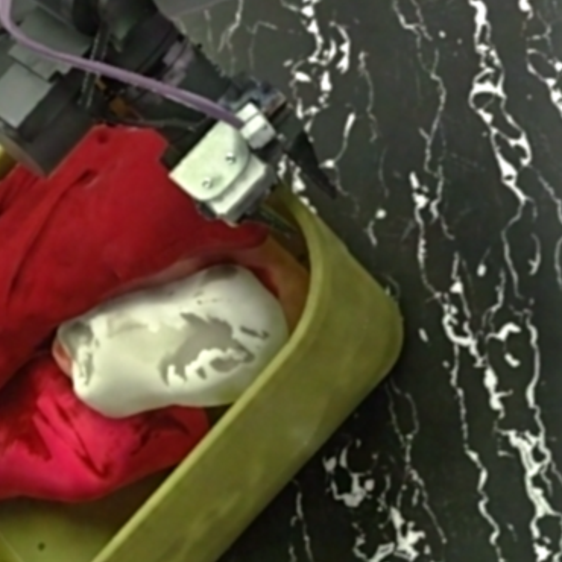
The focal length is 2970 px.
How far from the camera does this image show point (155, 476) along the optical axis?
2089 millimetres

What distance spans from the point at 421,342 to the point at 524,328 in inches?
3.00

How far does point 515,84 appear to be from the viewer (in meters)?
2.033

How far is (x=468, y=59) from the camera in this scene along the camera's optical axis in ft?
6.742

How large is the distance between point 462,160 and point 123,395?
0.931 feet

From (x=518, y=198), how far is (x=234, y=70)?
0.254m

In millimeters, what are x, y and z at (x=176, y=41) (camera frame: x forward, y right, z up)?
(1811, -63, 146)

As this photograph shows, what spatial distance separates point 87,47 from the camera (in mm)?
1769

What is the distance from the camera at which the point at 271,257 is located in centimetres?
198.0

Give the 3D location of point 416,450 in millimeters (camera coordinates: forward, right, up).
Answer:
(2001, 92, -114)

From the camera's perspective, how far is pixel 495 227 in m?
2.014

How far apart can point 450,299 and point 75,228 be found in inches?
10.28

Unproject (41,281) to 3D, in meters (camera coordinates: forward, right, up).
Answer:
(1.974, -0.159, 0.000)

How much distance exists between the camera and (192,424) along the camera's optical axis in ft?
6.684

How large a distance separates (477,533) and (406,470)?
71 mm

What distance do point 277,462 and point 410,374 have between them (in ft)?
0.368

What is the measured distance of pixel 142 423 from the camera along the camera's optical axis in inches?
79.31

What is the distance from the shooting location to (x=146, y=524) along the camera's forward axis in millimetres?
1895
